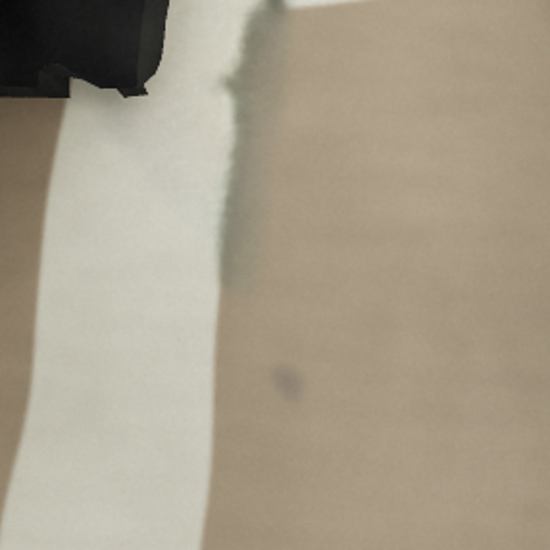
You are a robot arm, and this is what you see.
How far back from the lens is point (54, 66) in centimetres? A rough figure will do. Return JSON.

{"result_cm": 30}

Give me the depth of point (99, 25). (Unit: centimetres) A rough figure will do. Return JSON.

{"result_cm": 30}

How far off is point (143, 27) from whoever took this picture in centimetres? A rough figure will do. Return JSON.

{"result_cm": 31}

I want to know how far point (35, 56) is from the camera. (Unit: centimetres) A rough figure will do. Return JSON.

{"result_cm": 30}

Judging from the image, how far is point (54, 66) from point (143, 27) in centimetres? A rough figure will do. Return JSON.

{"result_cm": 2}

